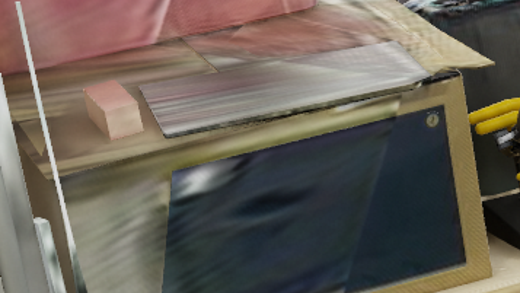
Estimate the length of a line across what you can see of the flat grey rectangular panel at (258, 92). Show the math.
Actual size ≈ 40.1 cm
Edge pixels: (151, 112), (420, 64)
Size in the image = √((420 - 151)² + (112 - 64)²) = 273 px
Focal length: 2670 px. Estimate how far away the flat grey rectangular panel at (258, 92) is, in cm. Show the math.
Distance from the camera = focal length × actual size / size in the image = 2670 × 40.1 / 273 = 392.2 cm
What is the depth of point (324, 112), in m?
3.828
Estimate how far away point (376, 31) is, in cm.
413.2
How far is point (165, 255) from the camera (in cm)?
381.4
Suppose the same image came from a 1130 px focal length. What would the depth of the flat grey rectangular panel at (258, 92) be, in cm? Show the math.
Distance from the camera = focal length × actual size / size in the image = 1130 × 40.1 / 273 = 166.0 cm
